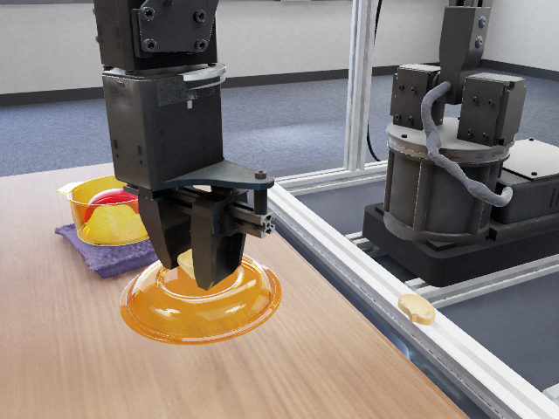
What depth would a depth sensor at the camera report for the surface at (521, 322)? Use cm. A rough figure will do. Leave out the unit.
39
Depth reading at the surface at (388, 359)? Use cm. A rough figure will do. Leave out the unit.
33
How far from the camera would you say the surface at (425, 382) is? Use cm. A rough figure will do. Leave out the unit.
31
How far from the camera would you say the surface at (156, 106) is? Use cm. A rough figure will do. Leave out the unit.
21
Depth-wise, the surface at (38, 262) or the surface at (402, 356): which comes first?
surface at (402, 356)
